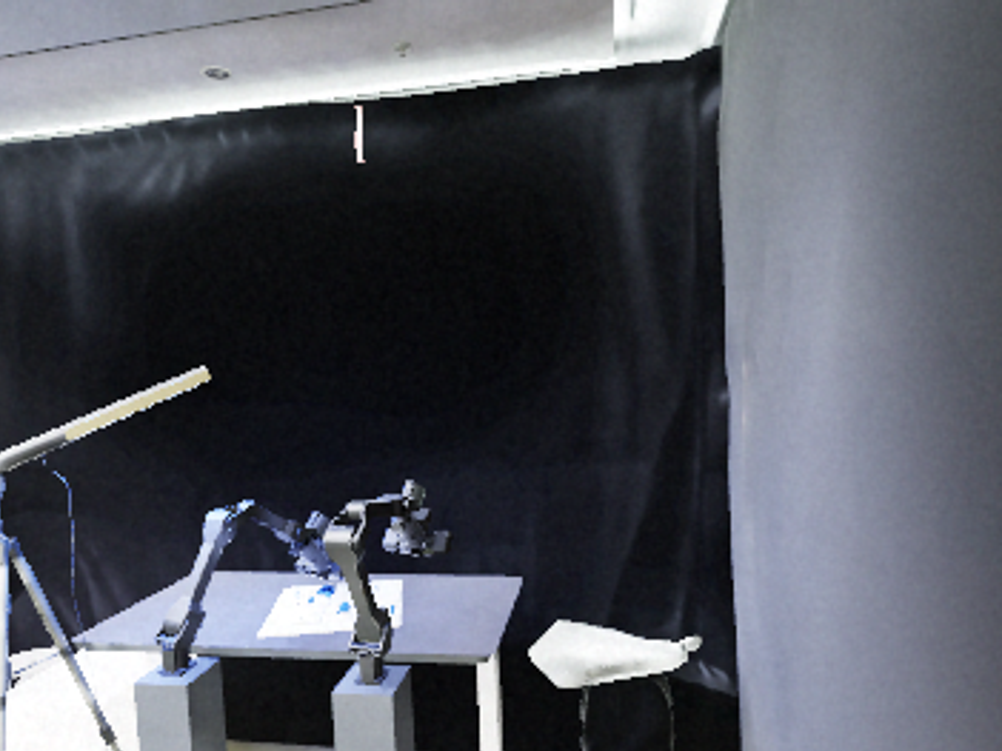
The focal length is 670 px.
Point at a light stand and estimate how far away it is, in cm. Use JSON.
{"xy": [75, 429], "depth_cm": 167.1}
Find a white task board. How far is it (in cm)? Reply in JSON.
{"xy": [292, 621], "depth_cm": 187.4}
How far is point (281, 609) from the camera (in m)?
1.991
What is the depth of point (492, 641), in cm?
171.7
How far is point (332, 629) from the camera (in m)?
1.823
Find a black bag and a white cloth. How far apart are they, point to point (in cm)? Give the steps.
Black bag: pixel (612, 712), depth ≈ 212.6 cm
White cloth: pixel (566, 641), depth ≈ 215.3 cm
Difference across the image ≈ 26.1 cm
Depth difference = 215.3 − 212.6 = 2.7 cm
Distance = √(difference across the image² + depth difference²) = √(26.1² + 2.7²) = 26.2 cm
